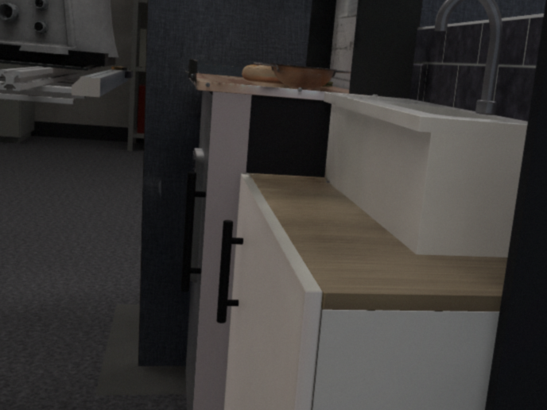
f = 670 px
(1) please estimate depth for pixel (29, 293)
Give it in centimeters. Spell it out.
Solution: One hundred seventy-six centimetres.
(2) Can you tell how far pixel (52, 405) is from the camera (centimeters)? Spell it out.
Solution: One hundred twenty-two centimetres.
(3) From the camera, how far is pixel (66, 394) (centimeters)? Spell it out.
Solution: One hundred twenty-seven centimetres.
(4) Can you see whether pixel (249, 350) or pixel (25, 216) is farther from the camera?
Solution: Pixel (25, 216).
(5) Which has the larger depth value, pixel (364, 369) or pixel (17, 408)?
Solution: Pixel (17, 408).
